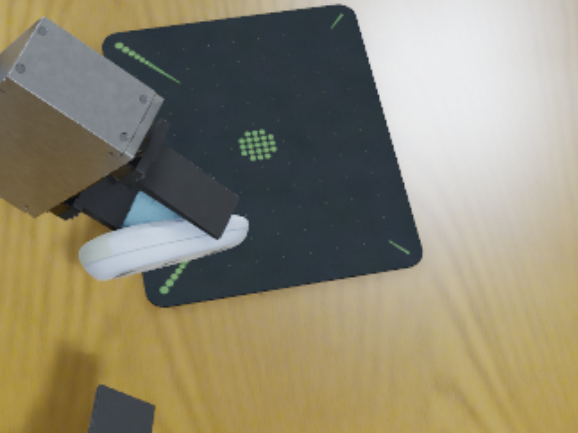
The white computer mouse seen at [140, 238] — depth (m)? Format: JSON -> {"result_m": 0.96}
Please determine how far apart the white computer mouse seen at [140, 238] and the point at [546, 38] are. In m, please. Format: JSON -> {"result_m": 0.48}
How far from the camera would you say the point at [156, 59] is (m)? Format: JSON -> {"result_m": 1.28}
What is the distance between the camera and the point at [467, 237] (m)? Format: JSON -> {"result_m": 1.21}
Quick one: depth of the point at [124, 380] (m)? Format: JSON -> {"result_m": 1.14}
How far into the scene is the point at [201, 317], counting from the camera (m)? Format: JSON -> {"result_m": 1.17}
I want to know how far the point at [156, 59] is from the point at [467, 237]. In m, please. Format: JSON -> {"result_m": 0.28}
